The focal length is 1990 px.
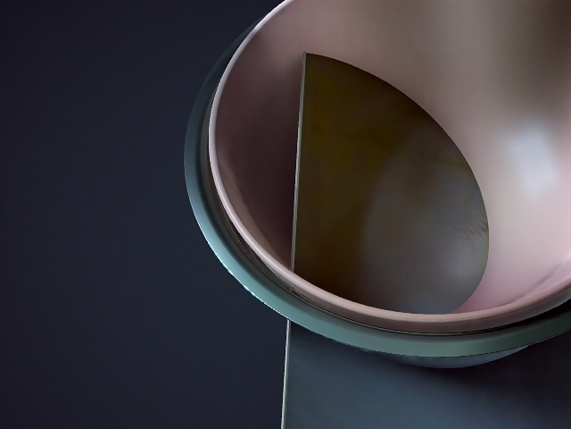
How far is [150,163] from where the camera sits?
1.572m

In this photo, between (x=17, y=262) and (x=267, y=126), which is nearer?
(x=267, y=126)

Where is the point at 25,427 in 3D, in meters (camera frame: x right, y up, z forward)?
(-0.187, -0.153, 1.431)

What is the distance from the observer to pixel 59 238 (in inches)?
60.30

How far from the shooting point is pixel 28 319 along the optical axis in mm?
1488

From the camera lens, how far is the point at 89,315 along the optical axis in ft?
4.879

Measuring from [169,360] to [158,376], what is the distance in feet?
0.051

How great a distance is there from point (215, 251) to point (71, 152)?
1.125 m

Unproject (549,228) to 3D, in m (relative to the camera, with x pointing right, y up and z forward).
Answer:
(0.067, -0.004, 0.507)

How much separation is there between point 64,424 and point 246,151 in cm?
95.9

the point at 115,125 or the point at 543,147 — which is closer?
the point at 543,147

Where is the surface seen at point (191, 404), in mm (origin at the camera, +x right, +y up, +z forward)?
(-68, -137, 1437)

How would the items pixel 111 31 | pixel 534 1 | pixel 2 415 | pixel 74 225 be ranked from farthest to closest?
pixel 111 31 → pixel 74 225 → pixel 2 415 → pixel 534 1

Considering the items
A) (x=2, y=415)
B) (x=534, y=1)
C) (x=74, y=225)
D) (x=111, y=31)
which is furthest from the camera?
(x=111, y=31)

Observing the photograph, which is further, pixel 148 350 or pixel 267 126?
pixel 148 350

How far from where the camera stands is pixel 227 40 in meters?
1.645

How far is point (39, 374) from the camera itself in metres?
1.458

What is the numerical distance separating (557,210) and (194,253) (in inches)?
40.09

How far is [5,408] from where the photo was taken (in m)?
1.442

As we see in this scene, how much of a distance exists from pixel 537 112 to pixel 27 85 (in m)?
1.145

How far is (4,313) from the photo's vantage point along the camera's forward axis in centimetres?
149.2

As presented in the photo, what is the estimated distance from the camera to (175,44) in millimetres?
1646

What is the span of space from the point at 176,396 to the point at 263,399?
6.4 cm
